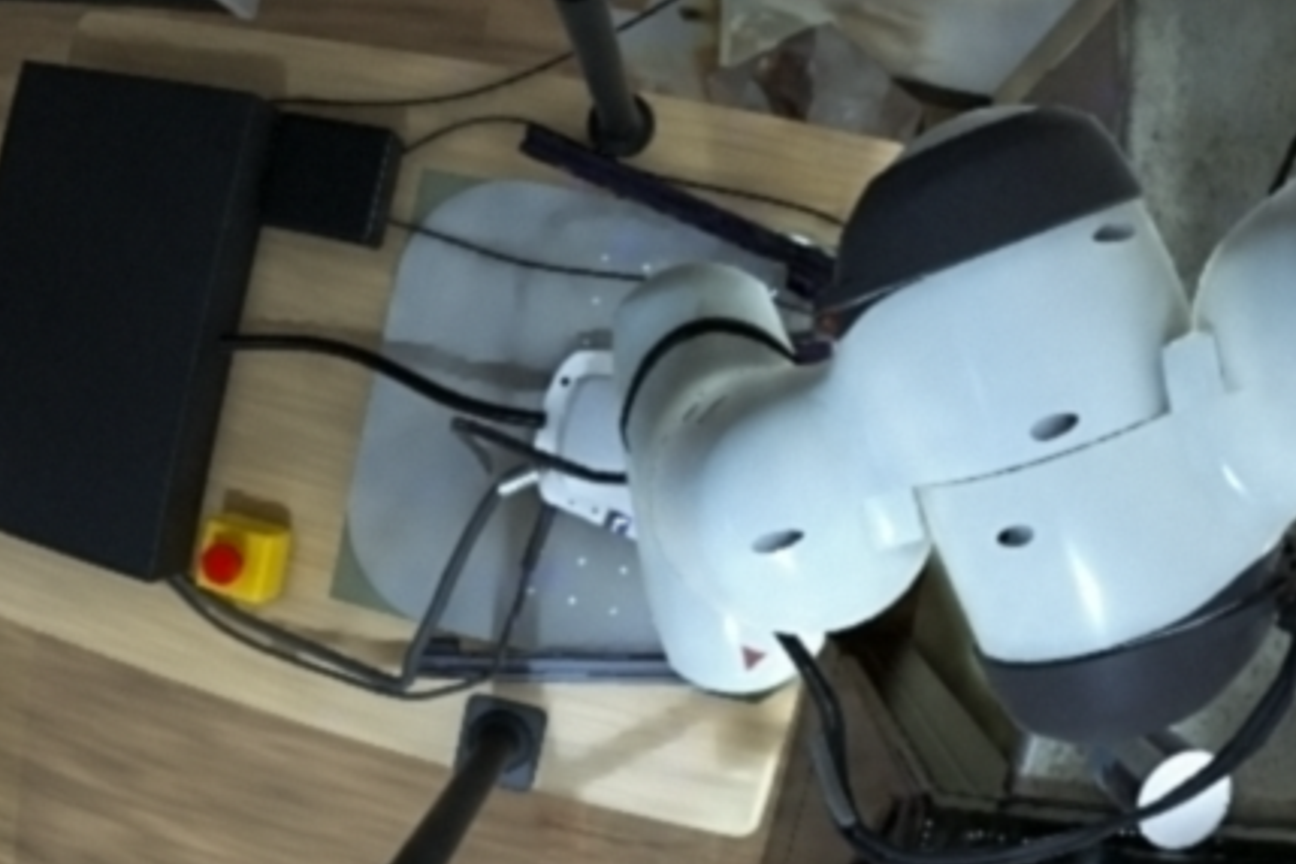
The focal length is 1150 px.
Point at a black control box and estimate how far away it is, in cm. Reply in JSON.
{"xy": [80, 376], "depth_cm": 107.1}
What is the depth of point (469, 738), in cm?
105.4
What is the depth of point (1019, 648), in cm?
32.4
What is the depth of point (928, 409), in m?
0.336
